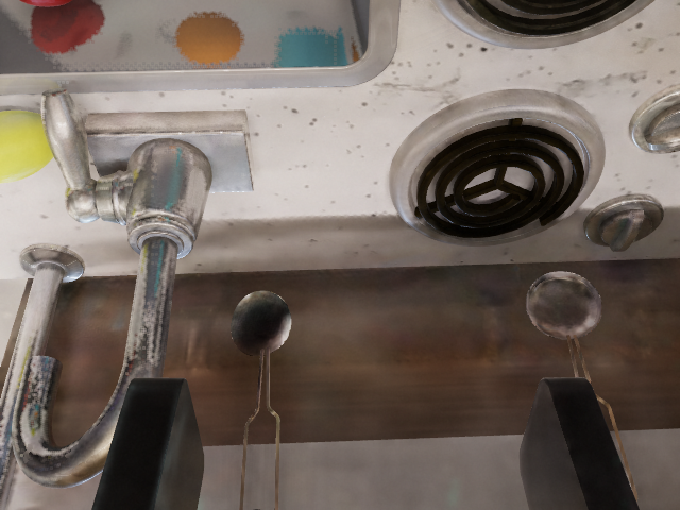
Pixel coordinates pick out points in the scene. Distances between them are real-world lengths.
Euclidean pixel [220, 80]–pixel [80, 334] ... 22.6 centimetres
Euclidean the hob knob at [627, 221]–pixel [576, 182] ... 7.1 centimetres
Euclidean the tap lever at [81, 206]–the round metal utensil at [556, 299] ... 29.0 centimetres
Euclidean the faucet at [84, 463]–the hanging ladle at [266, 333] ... 14.4 centimetres
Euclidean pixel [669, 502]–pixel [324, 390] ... 21.8 centimetres
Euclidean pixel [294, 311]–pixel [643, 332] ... 25.1 centimetres
